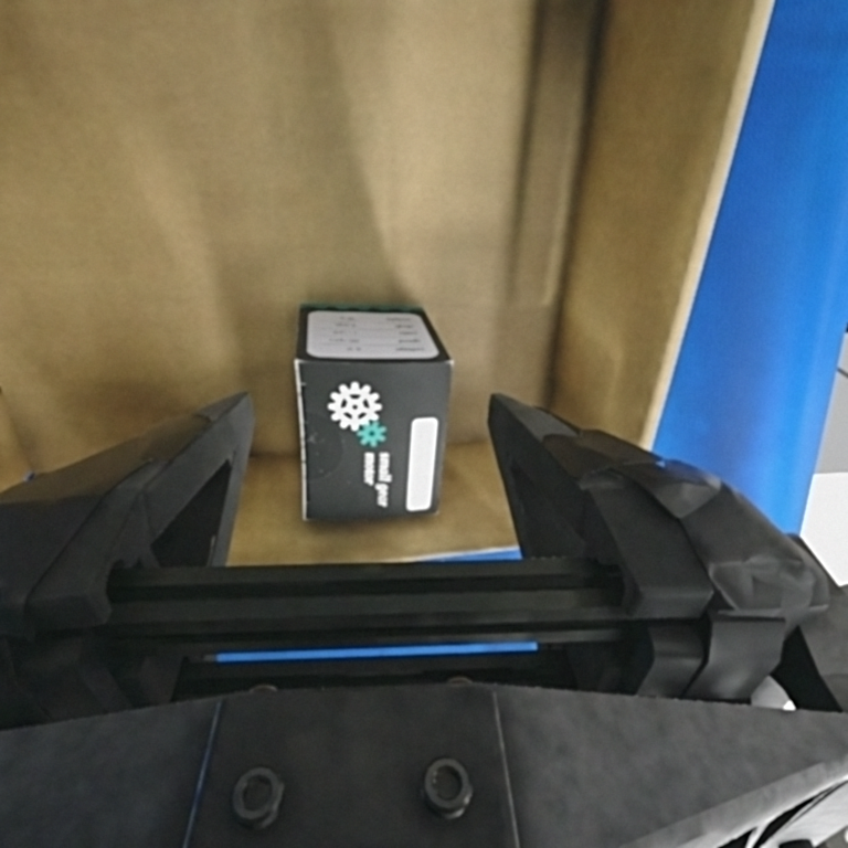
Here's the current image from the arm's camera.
How deep is the point at (x=265, y=354) relative to the fingertips, in the gripper's pointing direction?
A) 0.10 m
B) 0.05 m
-> B
Advance the TCP 0.03 m along its approach direction: would it remain short of the point at (x=426, y=222)?
A) No
B) Yes
-> B
Which is closer to the gripper's jaws: the point at (x=836, y=186), or the black box at (x=348, y=352)?
A) the point at (x=836, y=186)
B) the black box at (x=348, y=352)
-> B
Lateral shift needed to align the end effector with the point at (x=265, y=354)?
A) right: 0.04 m
B) left: 0.04 m
-> B
